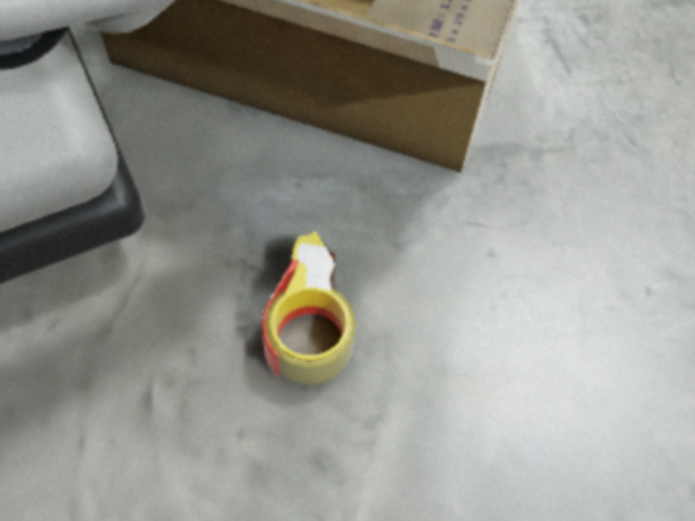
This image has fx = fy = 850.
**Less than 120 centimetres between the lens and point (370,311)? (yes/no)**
Yes.

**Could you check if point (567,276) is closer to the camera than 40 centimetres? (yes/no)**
No.

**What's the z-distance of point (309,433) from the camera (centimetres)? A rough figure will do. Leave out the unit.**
84

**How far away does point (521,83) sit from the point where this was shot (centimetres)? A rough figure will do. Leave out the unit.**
105

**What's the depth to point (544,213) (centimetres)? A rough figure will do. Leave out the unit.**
96

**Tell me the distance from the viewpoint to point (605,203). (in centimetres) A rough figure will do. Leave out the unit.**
97

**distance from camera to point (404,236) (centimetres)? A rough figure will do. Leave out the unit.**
94

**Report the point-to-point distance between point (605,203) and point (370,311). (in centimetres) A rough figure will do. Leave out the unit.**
31

